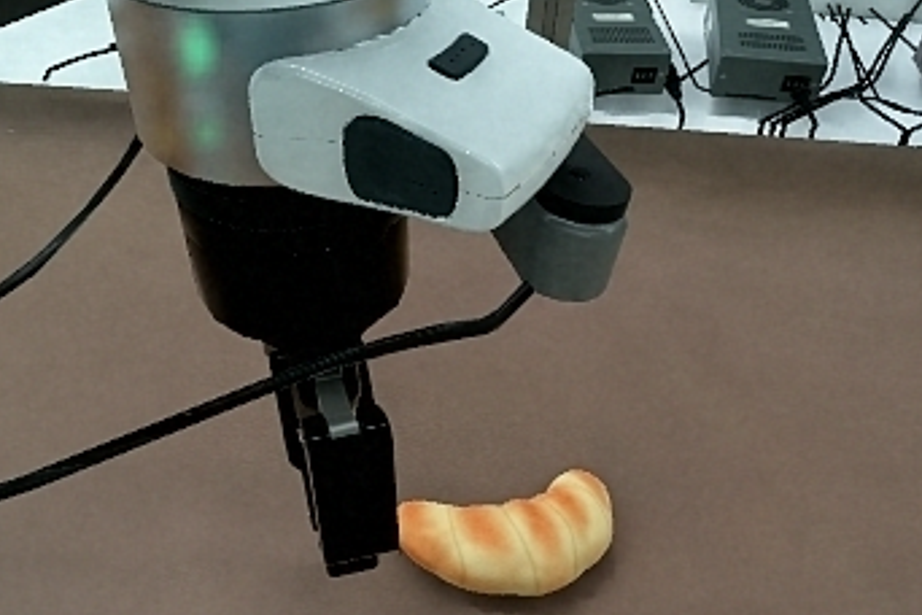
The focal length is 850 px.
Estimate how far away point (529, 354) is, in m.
0.606
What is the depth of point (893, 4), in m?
1.025
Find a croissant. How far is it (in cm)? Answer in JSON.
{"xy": [532, 538], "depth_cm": 44.9}
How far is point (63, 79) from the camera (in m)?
0.944
